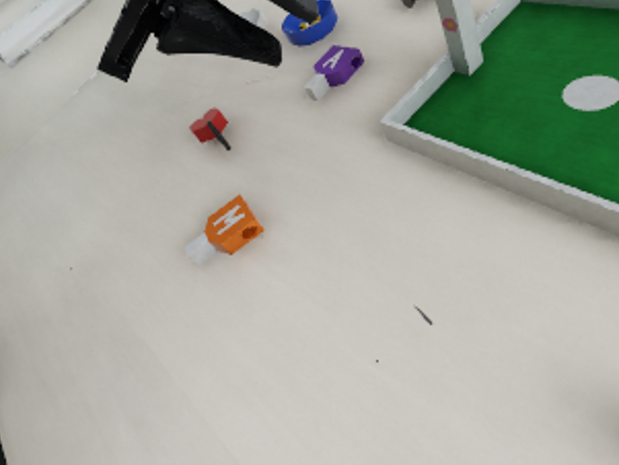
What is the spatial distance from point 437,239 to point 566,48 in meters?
0.16

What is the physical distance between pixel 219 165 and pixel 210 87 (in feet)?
0.46

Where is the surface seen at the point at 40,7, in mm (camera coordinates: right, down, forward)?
(-758, -634, 1138)

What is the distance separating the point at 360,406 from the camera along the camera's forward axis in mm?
244

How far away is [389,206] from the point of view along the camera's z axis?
0.989 feet

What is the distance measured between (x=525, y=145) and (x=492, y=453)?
0.17 m

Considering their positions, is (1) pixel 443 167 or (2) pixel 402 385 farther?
(1) pixel 443 167

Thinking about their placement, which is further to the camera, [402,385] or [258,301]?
[258,301]

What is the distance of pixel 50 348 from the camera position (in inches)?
14.12

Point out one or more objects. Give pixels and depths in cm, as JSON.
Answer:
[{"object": "letter", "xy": [334, 60], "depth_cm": 39.1}, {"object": "blue dish", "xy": [293, 31], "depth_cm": 45.7}]

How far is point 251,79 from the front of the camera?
1.513ft

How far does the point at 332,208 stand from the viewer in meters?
0.32

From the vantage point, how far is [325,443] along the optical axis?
0.24m

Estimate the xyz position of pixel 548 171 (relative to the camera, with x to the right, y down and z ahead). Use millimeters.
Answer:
(131, -37, 262)

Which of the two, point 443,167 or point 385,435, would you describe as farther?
point 443,167

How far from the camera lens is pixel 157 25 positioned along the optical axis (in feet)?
0.78

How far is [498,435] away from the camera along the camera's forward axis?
216 mm

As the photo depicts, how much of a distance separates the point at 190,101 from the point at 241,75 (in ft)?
0.22
